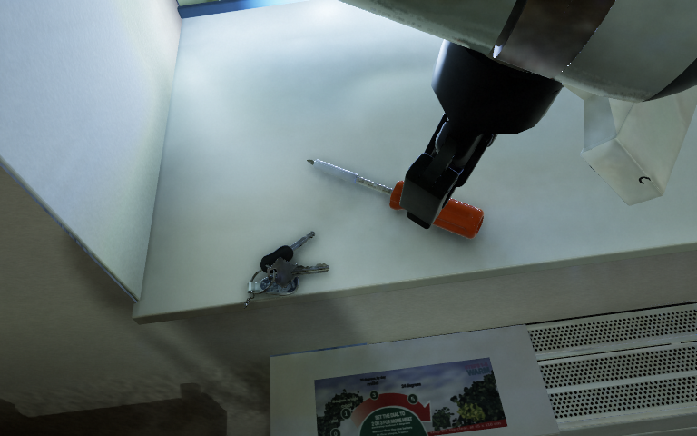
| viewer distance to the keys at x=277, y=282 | 462 millimeters |
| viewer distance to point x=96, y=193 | 425 millimeters |
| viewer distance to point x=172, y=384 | 658 millimeters |
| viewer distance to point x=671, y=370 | 557 millimeters |
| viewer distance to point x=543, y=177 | 512 millimeters |
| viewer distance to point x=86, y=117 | 426 millimeters |
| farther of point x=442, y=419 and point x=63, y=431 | Point x=63, y=431 |
